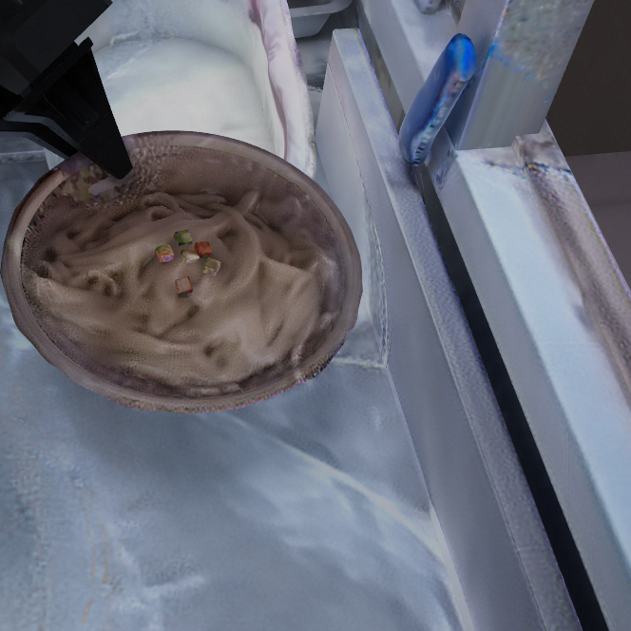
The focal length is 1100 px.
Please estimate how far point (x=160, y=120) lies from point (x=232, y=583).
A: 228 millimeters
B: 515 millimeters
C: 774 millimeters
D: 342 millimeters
D
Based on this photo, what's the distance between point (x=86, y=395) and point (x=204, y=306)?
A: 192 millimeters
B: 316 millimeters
A
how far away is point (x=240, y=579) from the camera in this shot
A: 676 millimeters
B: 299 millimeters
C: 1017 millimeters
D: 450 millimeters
A
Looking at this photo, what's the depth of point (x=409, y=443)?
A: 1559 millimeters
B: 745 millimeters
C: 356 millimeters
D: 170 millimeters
B
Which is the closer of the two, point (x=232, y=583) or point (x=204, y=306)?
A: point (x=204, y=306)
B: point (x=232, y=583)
A
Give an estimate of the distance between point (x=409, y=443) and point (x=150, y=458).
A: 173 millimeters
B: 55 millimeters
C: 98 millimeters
A
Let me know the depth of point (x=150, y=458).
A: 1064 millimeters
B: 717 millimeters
B
